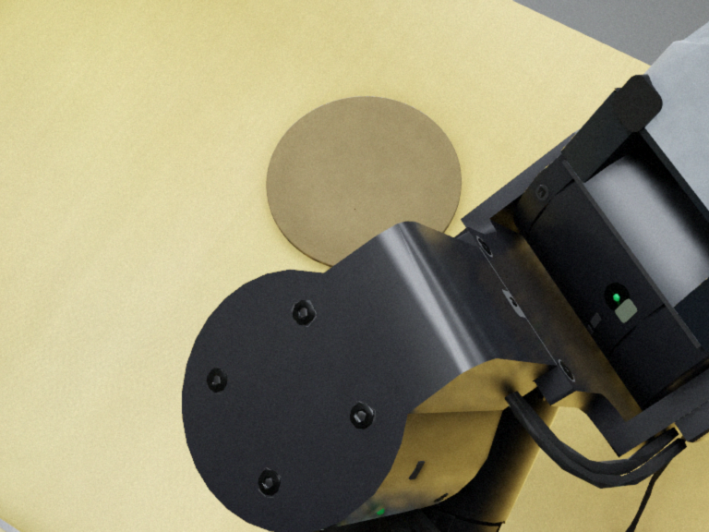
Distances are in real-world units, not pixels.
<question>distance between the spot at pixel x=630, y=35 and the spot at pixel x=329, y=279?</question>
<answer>~133.7 centimeters</answer>
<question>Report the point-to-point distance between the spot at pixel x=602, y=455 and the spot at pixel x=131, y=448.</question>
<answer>~22.2 centimeters</answer>
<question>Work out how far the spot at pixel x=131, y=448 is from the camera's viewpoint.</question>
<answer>~48.1 centimeters</answer>
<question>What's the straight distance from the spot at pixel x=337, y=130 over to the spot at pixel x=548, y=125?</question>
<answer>~11.3 centimeters</answer>
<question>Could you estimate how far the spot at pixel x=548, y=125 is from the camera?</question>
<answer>~53.9 centimeters</answer>
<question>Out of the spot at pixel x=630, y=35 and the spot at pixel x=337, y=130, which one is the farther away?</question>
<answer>the spot at pixel x=630, y=35</answer>
